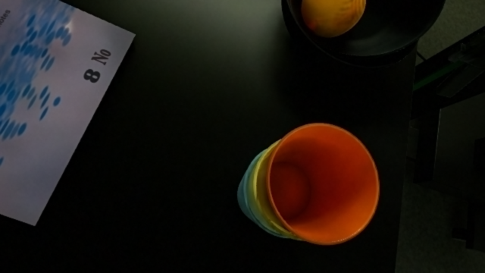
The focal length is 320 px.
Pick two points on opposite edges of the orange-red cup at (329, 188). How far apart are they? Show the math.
Real span ~ 7.8 cm
Edge pixels: (272, 150), (372, 217)
Apparent span = sqrt((372 - 272)**2 + (217 - 150)**2) = 120 px
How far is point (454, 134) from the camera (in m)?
1.087
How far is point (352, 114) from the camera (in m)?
0.395
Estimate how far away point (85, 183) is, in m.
0.314
